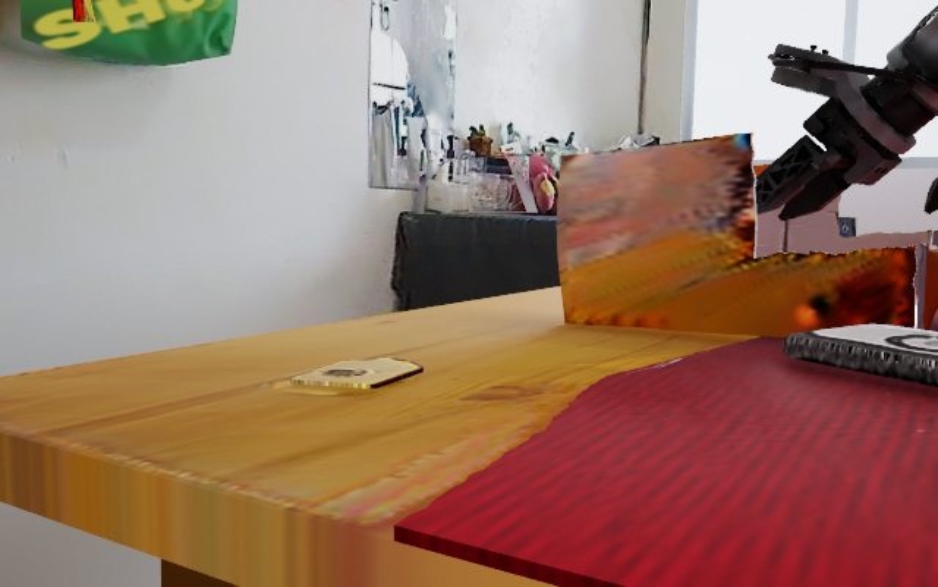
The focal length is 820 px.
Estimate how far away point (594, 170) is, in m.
0.544
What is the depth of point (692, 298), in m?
0.518
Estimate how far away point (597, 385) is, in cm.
35.1
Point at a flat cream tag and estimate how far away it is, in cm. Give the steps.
Pixel: (371, 372)
Edges: (306, 373), (418, 373)
Size in the image = 418 − 306 = 112 px
Real size ≈ 5.0 cm
Distance from the camera = focal length × real size ÷ size in the image = 820 × 5.0 ÷ 112 = 36.6 cm
